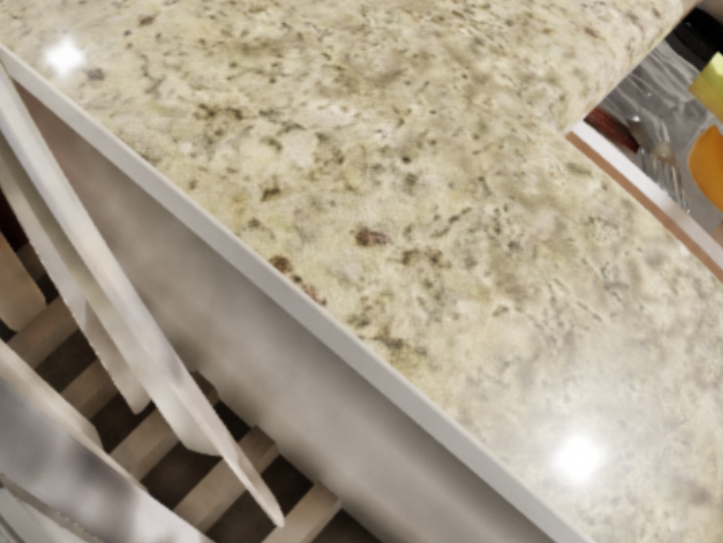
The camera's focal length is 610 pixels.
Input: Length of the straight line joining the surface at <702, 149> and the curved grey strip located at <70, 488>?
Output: 488 mm
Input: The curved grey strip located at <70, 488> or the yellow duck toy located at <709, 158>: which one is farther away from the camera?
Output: the yellow duck toy
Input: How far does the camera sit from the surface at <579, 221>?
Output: 219 mm
